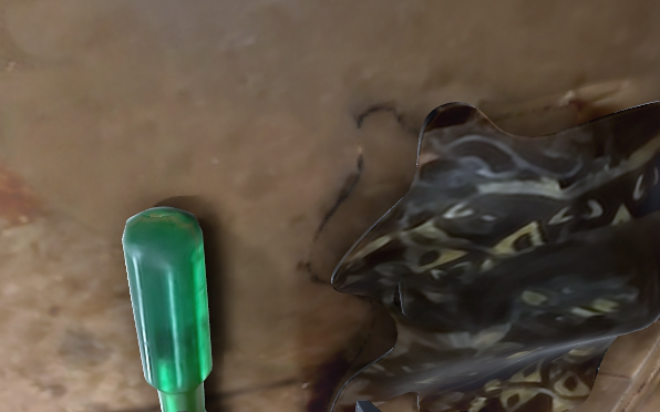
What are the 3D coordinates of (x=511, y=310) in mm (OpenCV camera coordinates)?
(50, 31, 133)

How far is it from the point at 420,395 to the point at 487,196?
0.095 meters

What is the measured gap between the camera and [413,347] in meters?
0.144

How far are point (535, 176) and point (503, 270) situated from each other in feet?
0.098

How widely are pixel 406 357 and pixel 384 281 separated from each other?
2.8 cm

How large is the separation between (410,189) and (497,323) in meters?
0.049

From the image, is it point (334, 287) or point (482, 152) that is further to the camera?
point (334, 287)

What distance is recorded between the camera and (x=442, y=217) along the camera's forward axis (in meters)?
0.117

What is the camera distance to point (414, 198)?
11.9 cm

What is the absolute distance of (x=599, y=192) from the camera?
0.362 ft

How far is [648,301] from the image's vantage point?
0.122 m

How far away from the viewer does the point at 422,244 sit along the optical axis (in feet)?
0.402

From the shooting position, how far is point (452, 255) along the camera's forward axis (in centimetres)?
12.4

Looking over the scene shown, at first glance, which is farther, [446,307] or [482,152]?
[446,307]

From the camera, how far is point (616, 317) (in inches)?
4.97

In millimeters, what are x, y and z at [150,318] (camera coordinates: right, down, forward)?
(-54, 34, 126)
